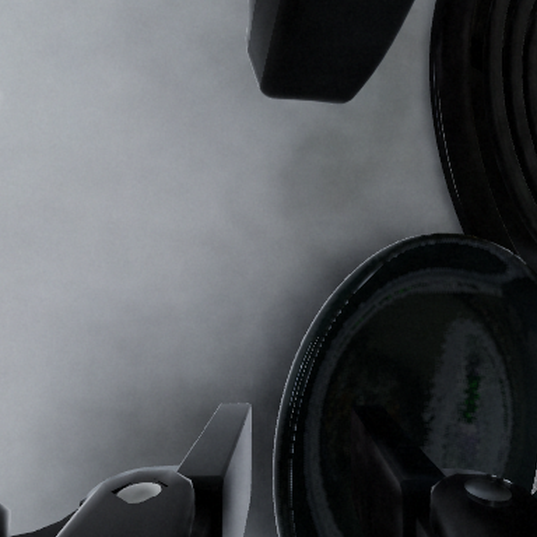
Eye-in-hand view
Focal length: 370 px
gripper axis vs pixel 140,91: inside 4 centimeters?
nope
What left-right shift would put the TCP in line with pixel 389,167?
right 3.5 centimeters
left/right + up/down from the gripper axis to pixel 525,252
right 13.6 centimeters / up 6.0 centimeters
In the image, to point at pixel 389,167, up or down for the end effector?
up
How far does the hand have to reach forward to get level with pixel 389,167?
4.8 centimeters
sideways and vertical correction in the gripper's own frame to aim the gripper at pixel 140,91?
left 4.3 centimeters / up 9.1 centimeters
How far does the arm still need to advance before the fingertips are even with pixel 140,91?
1.1 centimeters
